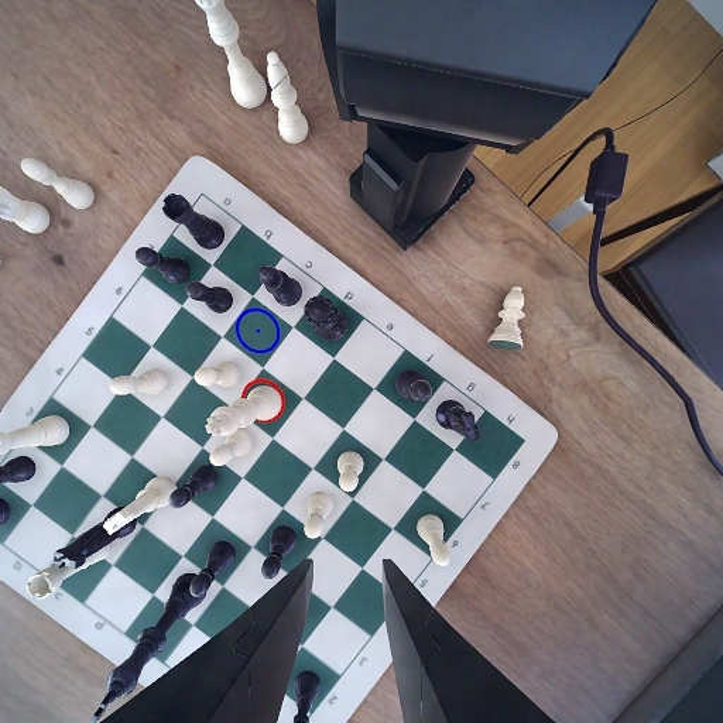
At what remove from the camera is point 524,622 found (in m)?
0.19

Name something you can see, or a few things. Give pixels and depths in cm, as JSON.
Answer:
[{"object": "black cable", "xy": [691, 417], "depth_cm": 17.2}, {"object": "black pawn", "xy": [209, 476], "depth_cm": 18.1}, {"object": "white pawn", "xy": [315, 520], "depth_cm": 16.0}]

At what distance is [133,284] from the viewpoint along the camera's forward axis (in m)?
0.18

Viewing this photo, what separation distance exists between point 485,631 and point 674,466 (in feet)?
0.65

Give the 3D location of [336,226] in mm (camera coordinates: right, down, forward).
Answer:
(-19, -104, 187)

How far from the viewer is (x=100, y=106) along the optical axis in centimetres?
18.5

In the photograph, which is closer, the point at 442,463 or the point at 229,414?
the point at 229,414

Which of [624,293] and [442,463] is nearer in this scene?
[442,463]

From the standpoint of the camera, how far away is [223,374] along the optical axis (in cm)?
17.2

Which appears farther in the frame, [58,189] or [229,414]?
[58,189]

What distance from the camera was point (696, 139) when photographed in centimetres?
91.3

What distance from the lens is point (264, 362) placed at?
185 mm

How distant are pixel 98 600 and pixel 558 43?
1.254 ft

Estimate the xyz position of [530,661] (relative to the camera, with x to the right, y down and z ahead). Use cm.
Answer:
(13.3, 23.7, 19.2)

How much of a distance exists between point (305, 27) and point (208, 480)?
34.9 centimetres

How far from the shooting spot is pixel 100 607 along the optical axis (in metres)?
0.19

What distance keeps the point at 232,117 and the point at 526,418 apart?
321 millimetres

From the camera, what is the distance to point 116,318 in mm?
185
